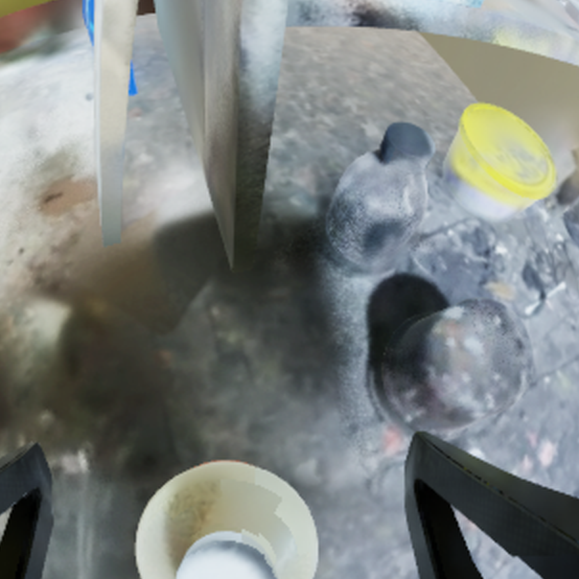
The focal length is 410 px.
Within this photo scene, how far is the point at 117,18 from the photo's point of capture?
131mm

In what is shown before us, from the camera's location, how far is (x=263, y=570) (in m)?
0.088

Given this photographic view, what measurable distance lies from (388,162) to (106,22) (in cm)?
16.9

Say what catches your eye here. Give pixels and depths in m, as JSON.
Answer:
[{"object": "beige board", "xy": [110, 81], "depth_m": 0.159}]

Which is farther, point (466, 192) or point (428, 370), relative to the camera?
point (466, 192)

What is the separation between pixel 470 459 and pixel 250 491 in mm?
77

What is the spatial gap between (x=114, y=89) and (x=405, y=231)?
19.5 cm

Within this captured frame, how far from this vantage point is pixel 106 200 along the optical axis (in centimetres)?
23.6

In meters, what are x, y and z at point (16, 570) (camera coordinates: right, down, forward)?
(-0.060, 0.063, 0.060)

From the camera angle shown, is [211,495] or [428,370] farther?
[428,370]

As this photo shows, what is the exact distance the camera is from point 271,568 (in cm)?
8.9

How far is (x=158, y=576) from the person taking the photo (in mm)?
105

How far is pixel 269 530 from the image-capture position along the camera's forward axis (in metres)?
0.114

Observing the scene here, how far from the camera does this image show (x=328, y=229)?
30.5 centimetres

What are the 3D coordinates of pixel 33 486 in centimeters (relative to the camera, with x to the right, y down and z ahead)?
(-5.9, 4.6, 7.4)

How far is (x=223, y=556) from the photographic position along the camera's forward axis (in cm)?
8.8

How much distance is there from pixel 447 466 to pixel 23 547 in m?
0.098

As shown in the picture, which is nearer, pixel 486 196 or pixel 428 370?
pixel 428 370
